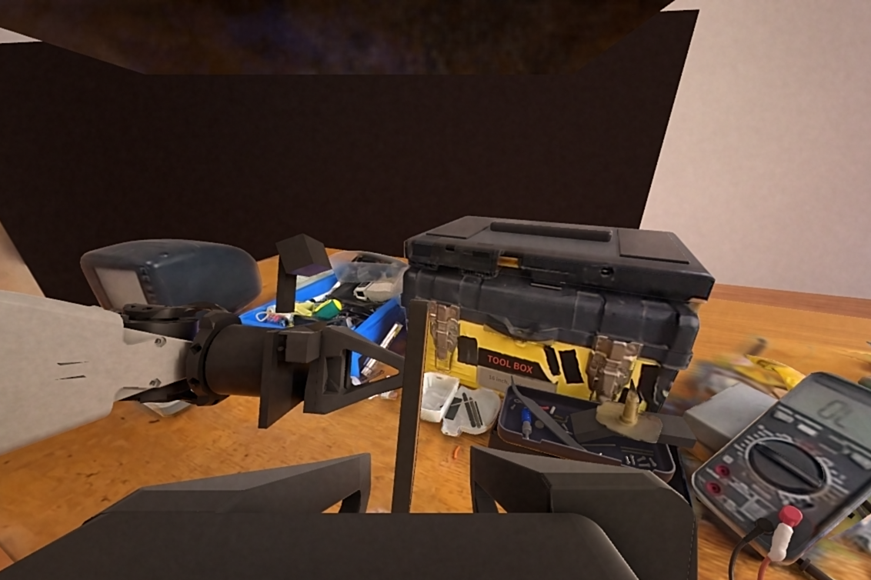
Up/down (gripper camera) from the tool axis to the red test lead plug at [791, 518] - Down.
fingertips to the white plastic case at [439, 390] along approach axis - 35.2 cm.
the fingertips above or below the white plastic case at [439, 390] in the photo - Below.
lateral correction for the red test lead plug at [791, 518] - Right.
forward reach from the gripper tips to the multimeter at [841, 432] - 15.8 cm.
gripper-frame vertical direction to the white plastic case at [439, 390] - Down.
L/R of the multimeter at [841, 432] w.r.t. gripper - Right.
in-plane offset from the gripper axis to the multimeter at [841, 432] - 36.1 cm to the right / 5.1 cm down.
